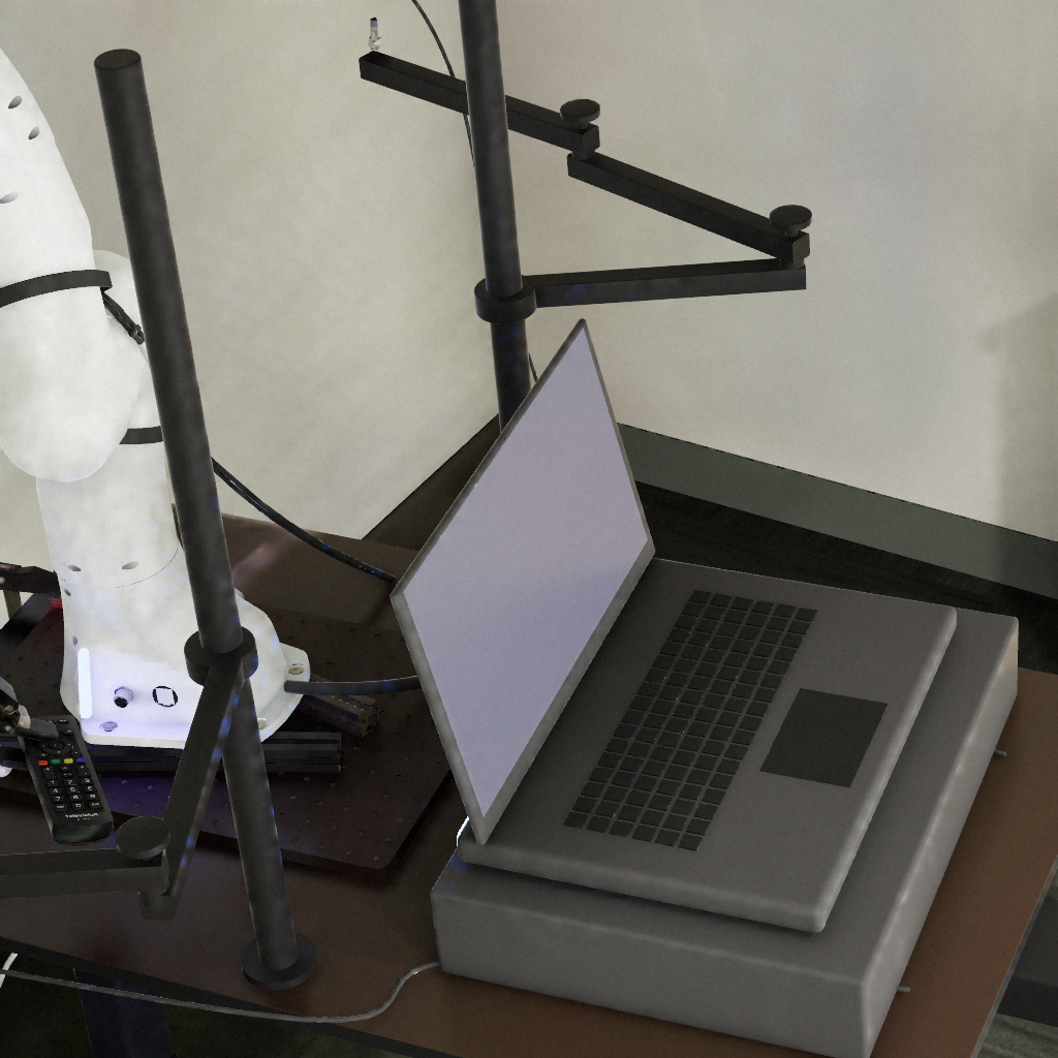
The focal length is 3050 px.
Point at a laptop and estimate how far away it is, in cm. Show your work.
Position in the image: (617, 780)
Opposite edges: (435, 529), (867, 825)
Apparent span = sqrt((867 - 435)^2 + (825 - 529)^2) = 524 px
True span ≈ 41.1 cm
Distance = focal length * true span / apparent span = 3050 * 41.1 / 524 = 239.2 cm
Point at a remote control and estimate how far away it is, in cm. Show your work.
Position in the image: (74, 821)
Opposite edges: (36, 788), (93, 768)
Apparent span = sqrt((93 - 36)^2 + (788 - 768)^2) = 60 px
True span ≈ 5.2 cm
Distance = focal length * true span / apparent span = 3050 * 5.2 / 60 = 264.3 cm
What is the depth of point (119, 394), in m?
2.458
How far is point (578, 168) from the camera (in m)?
2.797
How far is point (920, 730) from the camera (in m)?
2.504
